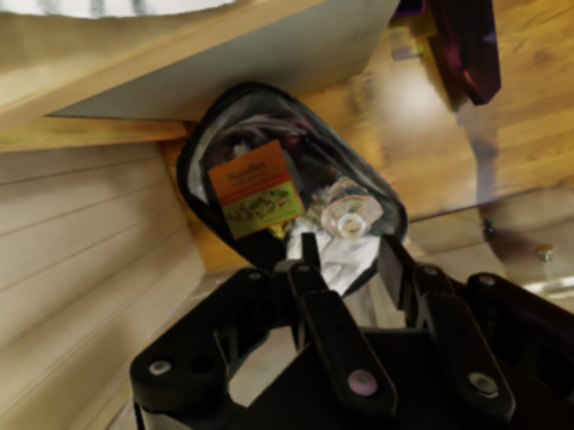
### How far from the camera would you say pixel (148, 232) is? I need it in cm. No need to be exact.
~92 centimeters

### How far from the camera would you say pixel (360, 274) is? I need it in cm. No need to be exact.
~52 centimeters

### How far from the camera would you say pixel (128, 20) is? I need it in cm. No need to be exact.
~11 centimeters

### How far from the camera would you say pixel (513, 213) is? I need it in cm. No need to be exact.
~84 centimeters

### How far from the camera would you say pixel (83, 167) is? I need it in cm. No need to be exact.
~74 centimeters

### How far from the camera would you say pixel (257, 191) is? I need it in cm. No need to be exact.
~49 centimeters

